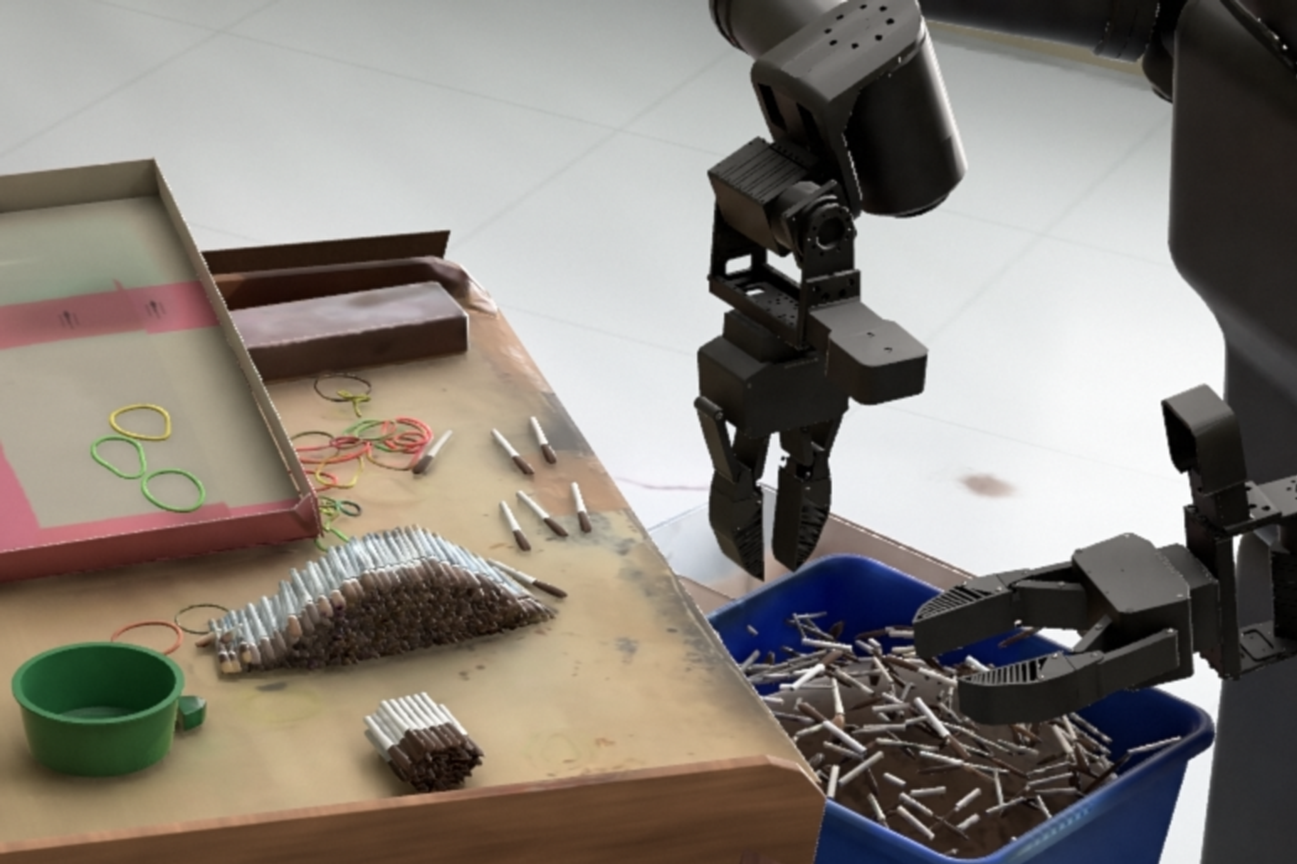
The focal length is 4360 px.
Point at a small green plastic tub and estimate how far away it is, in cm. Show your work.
Pixel: (69, 720)
Opposite edges: (23, 730), (184, 684)
Span in pixels = sqrt((184 - 23)^2 + (730 - 684)^2) = 167 px
Real span: about 9.6 cm
Distance = focal length * real span / span in pixels = 4360 * 9.6 / 167 = 250.6 cm
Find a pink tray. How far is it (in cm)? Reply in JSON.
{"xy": [108, 333], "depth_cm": 296.9}
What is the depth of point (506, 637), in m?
2.714
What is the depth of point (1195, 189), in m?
2.850
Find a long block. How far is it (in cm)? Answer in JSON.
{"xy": [281, 338], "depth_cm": 299.9}
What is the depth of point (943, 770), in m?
2.842
